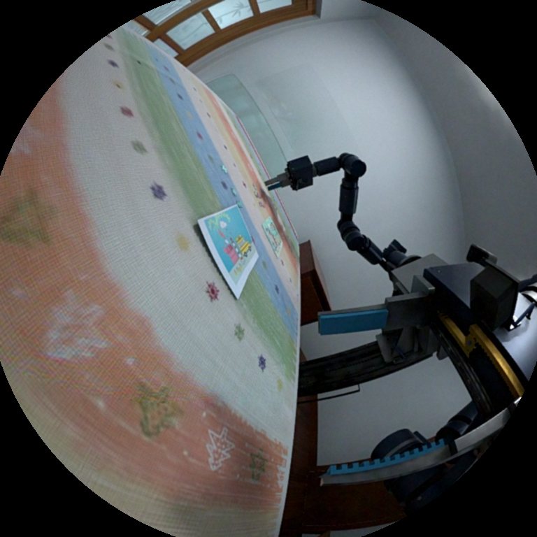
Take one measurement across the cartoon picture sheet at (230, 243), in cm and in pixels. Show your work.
Actual size ≈ 11.1 cm
Endpoints: (217, 212), (246, 281)
Apparent size = sqrt((246 - 217)^2 + (281 - 212)^2) = 75 px
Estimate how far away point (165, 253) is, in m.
0.155
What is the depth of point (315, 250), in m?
2.006
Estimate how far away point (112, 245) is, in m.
0.105
